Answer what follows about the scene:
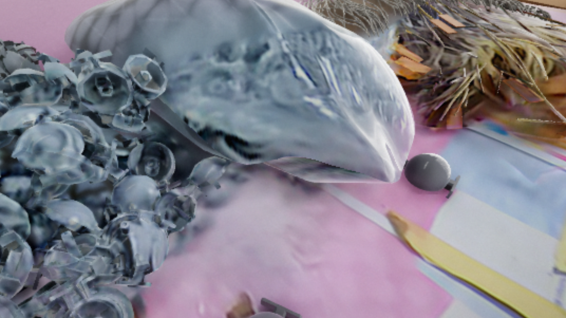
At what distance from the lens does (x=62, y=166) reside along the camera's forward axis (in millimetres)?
102

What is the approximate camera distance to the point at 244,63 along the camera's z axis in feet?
0.497

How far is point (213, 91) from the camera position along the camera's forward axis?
0.152 meters

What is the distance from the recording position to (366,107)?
0.149m

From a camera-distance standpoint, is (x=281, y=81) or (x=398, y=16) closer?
(x=281, y=81)

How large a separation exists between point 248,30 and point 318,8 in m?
0.221

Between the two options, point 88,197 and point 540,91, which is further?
point 540,91

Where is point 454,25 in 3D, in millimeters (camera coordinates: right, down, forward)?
(135, -107, 265)

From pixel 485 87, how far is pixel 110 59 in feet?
0.851

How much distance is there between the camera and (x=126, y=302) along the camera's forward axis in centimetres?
10.0

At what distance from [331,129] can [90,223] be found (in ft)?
0.367

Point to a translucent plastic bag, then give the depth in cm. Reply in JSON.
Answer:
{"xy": [232, 44], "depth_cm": 15.5}

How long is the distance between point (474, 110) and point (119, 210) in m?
0.239

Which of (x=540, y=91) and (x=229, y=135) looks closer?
(x=229, y=135)

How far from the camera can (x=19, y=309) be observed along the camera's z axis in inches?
3.36

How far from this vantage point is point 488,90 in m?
0.230

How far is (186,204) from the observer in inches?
5.66

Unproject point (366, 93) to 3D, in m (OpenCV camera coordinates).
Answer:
(0.040, -0.032, 0.154)
